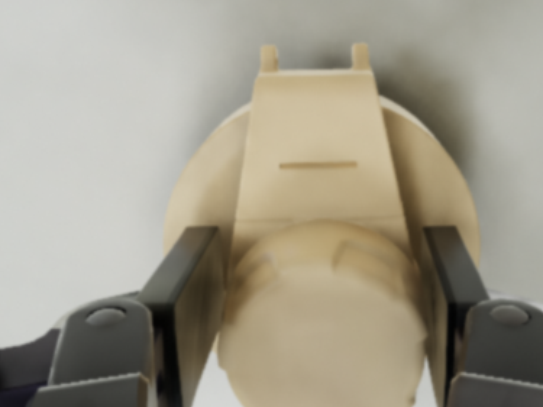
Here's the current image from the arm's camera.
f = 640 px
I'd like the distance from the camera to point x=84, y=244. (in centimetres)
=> around 17.7 cm
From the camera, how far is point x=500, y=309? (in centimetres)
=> around 8.6 cm
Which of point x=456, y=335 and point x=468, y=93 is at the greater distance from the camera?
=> point x=468, y=93
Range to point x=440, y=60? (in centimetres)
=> around 14.9 cm
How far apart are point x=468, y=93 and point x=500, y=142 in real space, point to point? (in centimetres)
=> around 1.5 cm
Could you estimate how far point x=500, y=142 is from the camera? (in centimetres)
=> around 15.3 cm
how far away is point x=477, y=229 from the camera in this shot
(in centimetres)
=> around 13.4 cm
